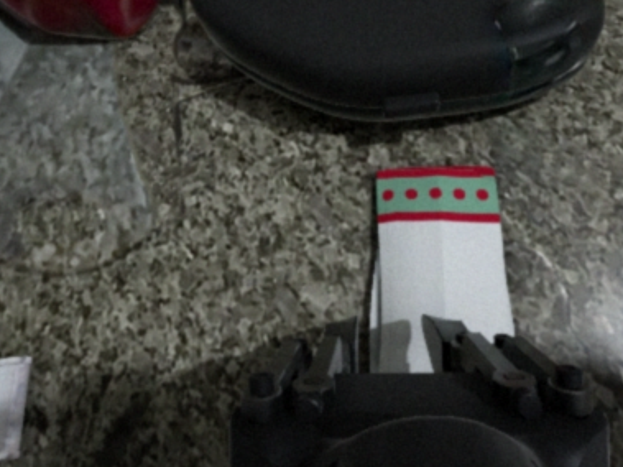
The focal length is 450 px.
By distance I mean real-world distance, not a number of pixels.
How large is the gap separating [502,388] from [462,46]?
18.7 centimetres

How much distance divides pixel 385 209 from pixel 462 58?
0.334ft

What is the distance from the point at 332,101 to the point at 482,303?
149 mm

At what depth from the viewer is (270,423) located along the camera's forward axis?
0.382 ft

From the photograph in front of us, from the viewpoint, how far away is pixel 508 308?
0.801 feet

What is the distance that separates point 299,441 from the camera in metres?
0.108

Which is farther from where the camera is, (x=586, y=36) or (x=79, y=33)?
(x=79, y=33)

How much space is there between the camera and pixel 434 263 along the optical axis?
0.251 metres

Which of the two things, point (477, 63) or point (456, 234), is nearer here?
point (477, 63)

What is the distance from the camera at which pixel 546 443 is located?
0.101 m

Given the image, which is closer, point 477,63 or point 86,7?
point 477,63

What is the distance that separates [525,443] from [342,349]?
0.242ft

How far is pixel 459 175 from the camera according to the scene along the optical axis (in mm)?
275

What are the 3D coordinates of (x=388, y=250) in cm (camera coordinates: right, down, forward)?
(4.8, 0.9, 26.7)

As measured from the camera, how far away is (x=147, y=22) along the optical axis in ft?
1.240

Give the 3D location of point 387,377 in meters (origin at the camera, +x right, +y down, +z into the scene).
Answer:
(0.024, 0.041, 0.138)

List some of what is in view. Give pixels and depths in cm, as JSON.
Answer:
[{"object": "black sandwich maker", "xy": [466, 40], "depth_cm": 22.9}]

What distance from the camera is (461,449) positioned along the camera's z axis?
3.08 inches
